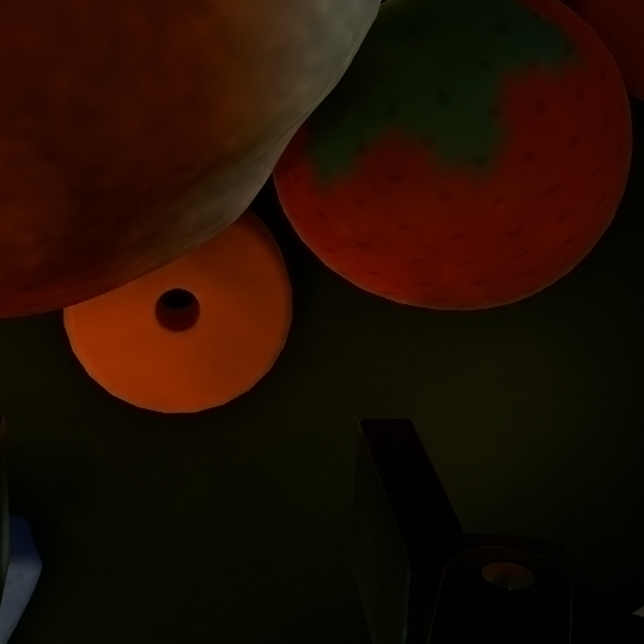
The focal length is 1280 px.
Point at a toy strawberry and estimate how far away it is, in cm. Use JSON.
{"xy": [516, 95], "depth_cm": 16.0}
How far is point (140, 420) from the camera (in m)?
0.223
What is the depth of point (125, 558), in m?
0.232
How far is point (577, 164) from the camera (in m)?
0.163
